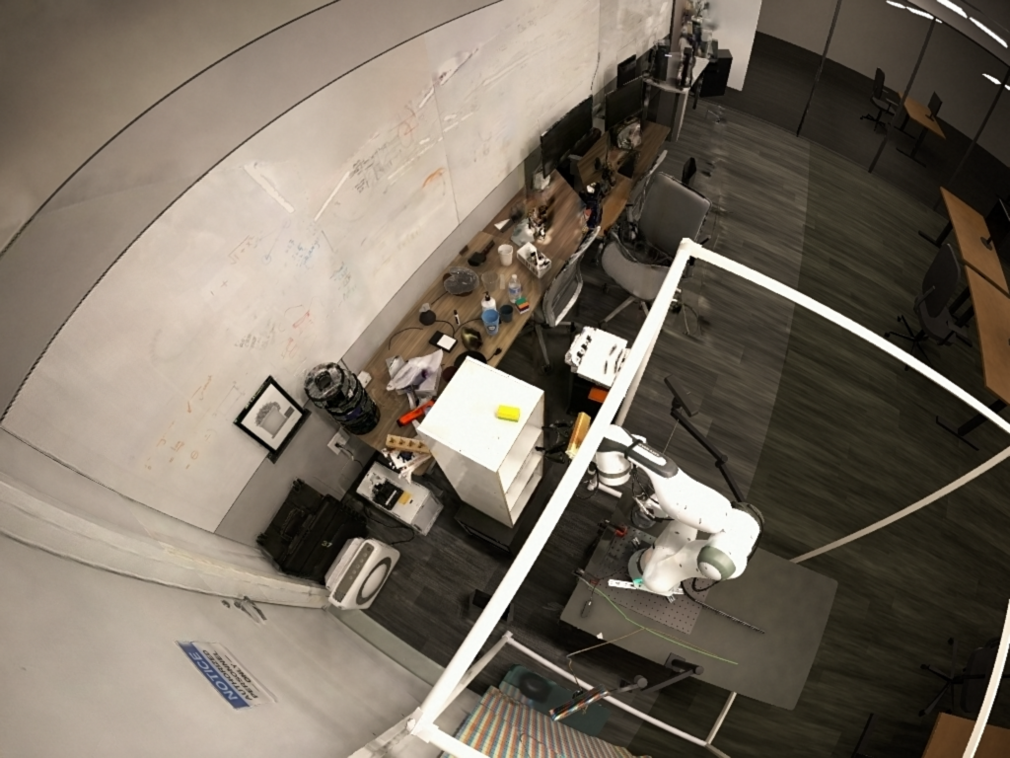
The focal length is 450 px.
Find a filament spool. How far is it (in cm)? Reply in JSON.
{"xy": [316, 388], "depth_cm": 182.8}
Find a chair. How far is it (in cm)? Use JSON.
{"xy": [625, 262], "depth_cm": 292.9}
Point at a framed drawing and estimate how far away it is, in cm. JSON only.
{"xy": [274, 415], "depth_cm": 184.0}
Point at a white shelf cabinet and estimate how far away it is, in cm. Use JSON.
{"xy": [449, 428], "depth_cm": 140.4}
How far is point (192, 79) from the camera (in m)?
0.872
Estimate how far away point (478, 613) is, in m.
2.336
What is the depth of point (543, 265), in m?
2.557
